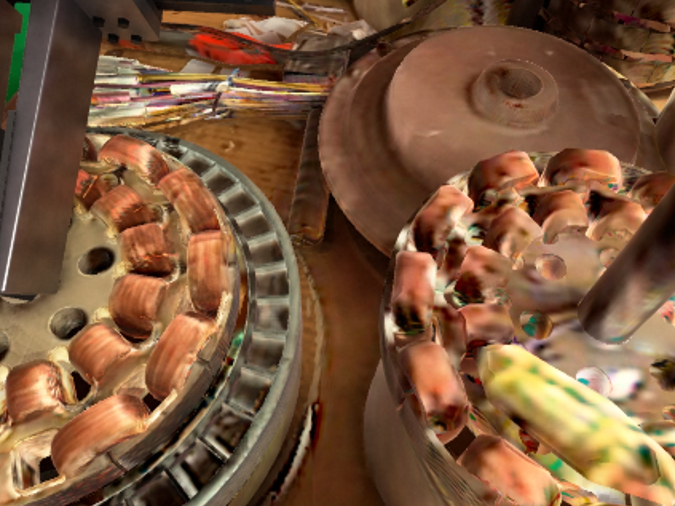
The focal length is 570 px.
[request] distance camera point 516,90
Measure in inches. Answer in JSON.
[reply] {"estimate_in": 10.3}
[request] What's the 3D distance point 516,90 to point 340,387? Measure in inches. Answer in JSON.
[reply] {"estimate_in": 6.2}
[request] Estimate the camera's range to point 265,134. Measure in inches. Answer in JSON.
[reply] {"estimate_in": 12.6}
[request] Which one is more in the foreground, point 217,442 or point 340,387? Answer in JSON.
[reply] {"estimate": "point 217,442"}
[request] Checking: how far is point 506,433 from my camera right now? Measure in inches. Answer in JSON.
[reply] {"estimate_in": 5.4}
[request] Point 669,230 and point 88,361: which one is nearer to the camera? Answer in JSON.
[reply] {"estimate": "point 669,230"}
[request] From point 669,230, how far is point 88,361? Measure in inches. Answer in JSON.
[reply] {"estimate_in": 6.2}
